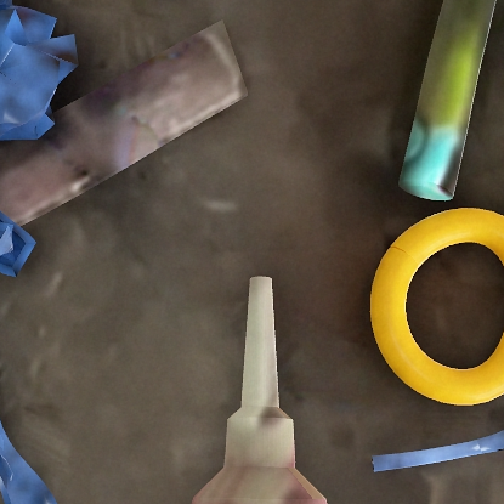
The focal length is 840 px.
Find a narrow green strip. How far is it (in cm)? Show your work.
Position in the image: (420, 171)
Endpoints: (427, 59), (479, 70)
Apparent size = √((479 − 427)² + (70 − 59)²) = 53 px
Real size ≈ 1.1 cm
Depth = focal length × real size ÷ apparent size = 840 × 1.1 ÷ 53 = 17.4 cm
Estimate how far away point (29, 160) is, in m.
0.176
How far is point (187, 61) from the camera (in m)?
0.179
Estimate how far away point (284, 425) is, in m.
0.145
